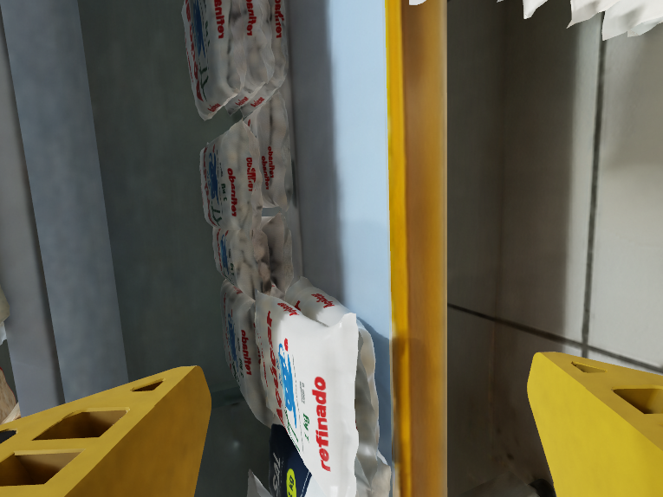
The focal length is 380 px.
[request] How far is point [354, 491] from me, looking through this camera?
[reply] Looks like 0.286 meters.
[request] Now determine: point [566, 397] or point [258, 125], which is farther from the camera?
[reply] Farther: point [258, 125]
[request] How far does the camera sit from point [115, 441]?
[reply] Roughly 0.061 meters from the viewpoint.
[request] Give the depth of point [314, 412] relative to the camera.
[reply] The depth is 0.303 meters.
